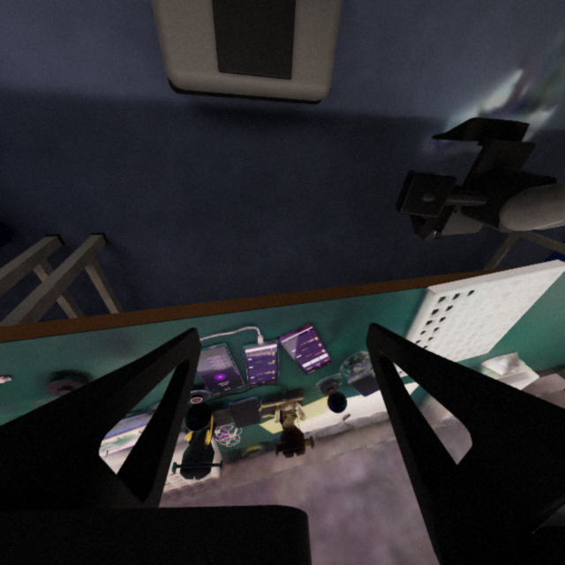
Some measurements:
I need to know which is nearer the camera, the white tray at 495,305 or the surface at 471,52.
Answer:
white tray at 495,305
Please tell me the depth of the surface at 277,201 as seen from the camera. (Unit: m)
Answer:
1.022
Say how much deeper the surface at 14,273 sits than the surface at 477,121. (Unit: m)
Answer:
0.468
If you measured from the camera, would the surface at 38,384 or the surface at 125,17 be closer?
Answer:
surface at 38,384
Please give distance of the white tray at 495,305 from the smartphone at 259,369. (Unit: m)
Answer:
0.600
